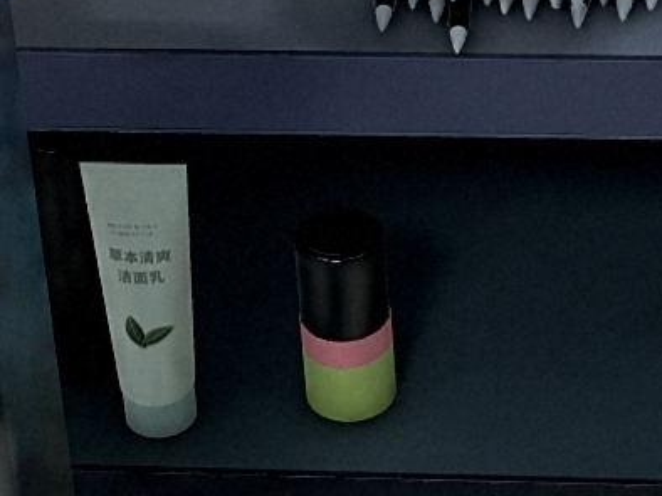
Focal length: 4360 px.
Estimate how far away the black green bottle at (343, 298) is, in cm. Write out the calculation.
Physical size: about 11.7 cm
Endpoints: (336, 206), (353, 421)
Size in pixels = sqrt((353 - 336)^2 + (421 - 206)^2) = 216 px
Distance from the camera = focal length * physical size / size in pixels = 4360 * 11.7 / 216 = 236.2 cm
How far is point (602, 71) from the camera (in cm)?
205.9
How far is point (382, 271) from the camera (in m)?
2.219
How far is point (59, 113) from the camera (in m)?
2.086
